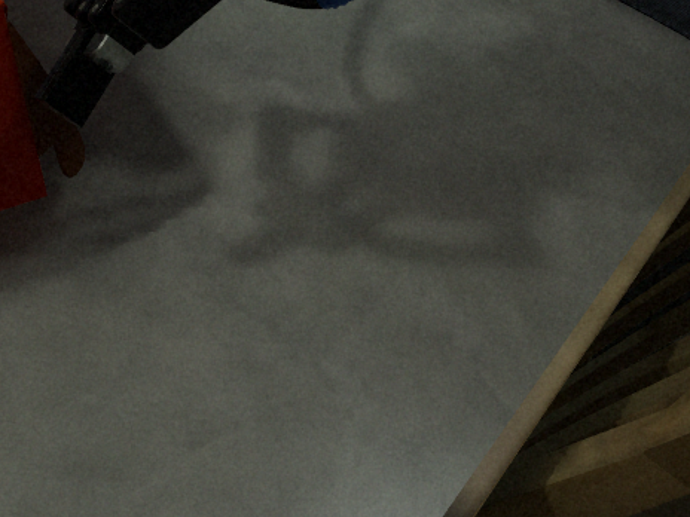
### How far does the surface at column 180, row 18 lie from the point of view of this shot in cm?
40.7 cm

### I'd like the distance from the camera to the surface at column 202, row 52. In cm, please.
59.2 cm

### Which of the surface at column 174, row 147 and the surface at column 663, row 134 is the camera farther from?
the surface at column 663, row 134

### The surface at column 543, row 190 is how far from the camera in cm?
60.0 cm

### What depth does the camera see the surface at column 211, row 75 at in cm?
58.3 cm

